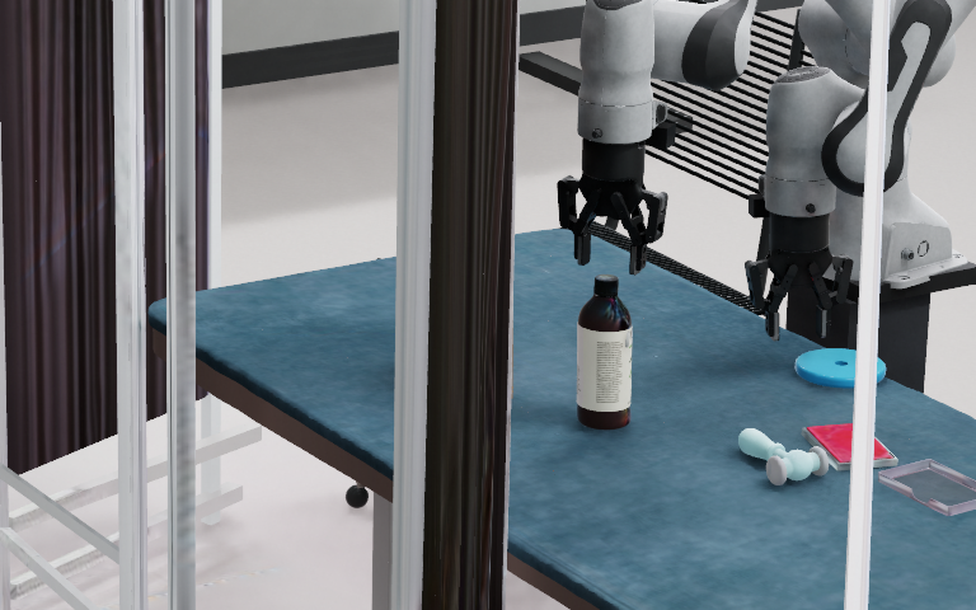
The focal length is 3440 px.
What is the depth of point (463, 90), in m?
3.431
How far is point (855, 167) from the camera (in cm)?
415.3
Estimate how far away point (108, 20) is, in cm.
517.9
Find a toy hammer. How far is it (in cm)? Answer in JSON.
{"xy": [775, 453], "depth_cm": 407.9}
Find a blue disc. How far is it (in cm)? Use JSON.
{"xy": [827, 371], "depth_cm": 436.7}
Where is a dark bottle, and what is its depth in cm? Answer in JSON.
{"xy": [601, 407], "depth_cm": 417.8}
